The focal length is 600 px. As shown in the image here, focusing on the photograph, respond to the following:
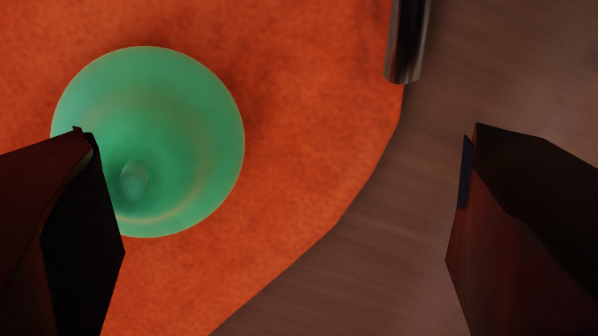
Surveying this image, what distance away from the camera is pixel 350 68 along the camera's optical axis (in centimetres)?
14.0

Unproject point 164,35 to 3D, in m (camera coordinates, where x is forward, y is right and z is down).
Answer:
(0.138, -0.031, -0.031)

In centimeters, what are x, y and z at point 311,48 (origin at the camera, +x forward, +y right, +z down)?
(13.9, 0.3, -2.8)

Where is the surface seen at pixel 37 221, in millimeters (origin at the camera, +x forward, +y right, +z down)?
(63, -28, 6)

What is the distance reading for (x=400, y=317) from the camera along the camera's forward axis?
0.579 ft

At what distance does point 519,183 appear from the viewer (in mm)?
68

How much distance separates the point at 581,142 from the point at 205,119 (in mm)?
98

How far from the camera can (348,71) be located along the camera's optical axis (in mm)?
140

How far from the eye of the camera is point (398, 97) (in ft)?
0.457

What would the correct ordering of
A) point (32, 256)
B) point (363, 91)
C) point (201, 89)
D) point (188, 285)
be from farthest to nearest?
1. point (188, 285)
2. point (363, 91)
3. point (201, 89)
4. point (32, 256)

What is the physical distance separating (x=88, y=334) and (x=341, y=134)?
85 mm

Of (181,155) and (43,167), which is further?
(181,155)

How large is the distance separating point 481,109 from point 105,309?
0.339 feet

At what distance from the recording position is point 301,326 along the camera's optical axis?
17.7cm

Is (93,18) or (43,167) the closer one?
(43,167)

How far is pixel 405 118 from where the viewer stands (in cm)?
15.0

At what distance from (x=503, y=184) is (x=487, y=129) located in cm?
1.9

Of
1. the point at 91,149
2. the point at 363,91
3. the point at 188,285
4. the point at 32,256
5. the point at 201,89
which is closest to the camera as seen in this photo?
the point at 32,256

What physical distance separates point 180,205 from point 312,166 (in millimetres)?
50

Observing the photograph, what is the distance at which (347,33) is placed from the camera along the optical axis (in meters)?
0.137

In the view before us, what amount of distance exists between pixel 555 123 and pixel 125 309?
0.127 m

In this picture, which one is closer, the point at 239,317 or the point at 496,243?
the point at 496,243

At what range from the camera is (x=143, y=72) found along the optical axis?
0.377 ft
